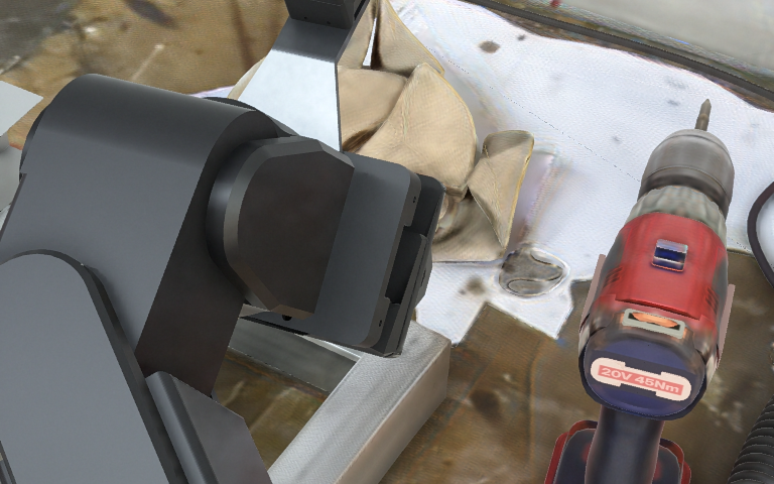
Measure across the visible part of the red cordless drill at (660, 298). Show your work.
Real span: about 6.3 cm
Edges: (590, 283), (729, 314)
Span in the image = sqrt((729 - 590)^2 + (314 - 283)^2) = 142 px
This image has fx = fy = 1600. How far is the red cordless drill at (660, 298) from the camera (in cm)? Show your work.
Distance = focal length * real span / span in the image = 1600 * 6.3 / 142 = 71.0 cm
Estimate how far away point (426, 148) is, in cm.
99.6
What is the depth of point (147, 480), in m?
0.422
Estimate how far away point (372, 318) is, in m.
0.552
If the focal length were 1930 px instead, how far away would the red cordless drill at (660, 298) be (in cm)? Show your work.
Distance = focal length * real span / span in the image = 1930 * 6.3 / 142 = 85.6 cm
